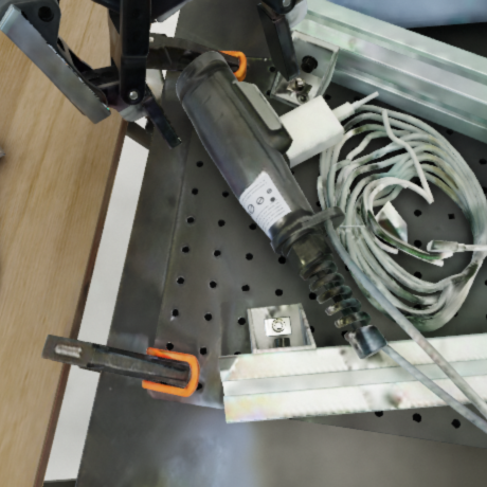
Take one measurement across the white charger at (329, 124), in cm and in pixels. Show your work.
Physical size ~ 4.0 cm
Edge pixels: (315, 97), (339, 141)
Size in the image = sqrt((339 - 315)**2 + (141 - 97)**2) = 50 px
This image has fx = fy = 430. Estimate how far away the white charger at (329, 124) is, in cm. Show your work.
Depth = focal length * physical size / size in the image = 430 * 4.0 / 50 = 34.4 cm
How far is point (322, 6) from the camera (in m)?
0.354
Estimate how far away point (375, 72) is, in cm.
34.4
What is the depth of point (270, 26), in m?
0.218
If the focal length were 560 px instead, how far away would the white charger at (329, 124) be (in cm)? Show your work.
Depth = focal length * physical size / size in the image = 560 * 4.0 / 50 = 44.8 cm
